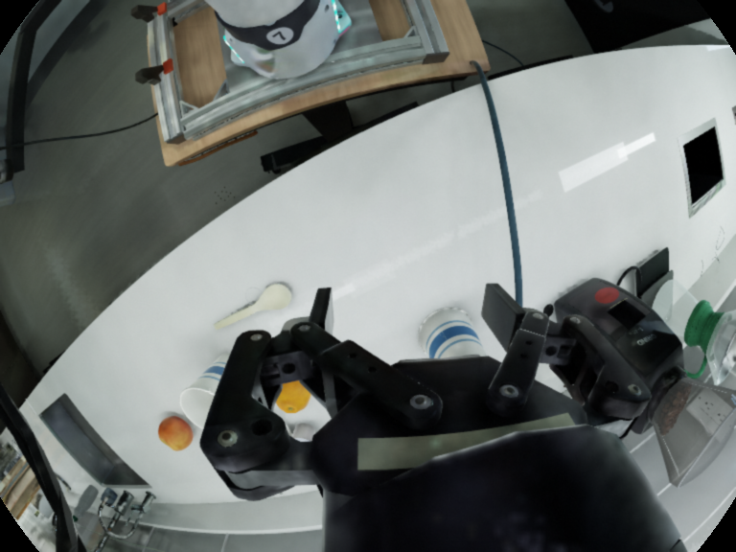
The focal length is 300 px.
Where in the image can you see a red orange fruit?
(169,432)

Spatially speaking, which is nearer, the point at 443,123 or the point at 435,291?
the point at 443,123

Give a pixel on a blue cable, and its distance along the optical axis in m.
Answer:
(507, 185), 0.277 m

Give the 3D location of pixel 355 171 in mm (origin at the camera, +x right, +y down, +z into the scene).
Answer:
(-16, -133, 359)

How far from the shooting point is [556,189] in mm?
368

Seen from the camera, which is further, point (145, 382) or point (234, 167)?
point (234, 167)

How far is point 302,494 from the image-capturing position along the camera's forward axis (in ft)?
1.833

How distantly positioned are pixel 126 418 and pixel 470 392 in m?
0.819

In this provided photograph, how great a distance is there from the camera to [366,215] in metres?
0.377

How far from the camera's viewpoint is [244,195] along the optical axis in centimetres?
118.3

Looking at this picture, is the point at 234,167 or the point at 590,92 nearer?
the point at 590,92

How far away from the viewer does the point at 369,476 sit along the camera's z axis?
0.056 meters

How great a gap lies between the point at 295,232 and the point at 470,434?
354 millimetres

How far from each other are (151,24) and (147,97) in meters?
1.088

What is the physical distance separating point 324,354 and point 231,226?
0.346 m

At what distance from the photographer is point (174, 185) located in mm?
1147

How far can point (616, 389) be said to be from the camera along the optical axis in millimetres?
69

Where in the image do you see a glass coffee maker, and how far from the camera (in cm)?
(688, 323), 30.6 cm

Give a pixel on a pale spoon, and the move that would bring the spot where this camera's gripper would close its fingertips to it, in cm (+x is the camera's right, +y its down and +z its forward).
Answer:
(282, 296), offset (-14.4, 2.0, 23.5)

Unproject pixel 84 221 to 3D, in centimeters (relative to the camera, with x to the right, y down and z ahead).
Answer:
(-167.8, -32.1, 116.0)

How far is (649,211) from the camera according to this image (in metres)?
0.377
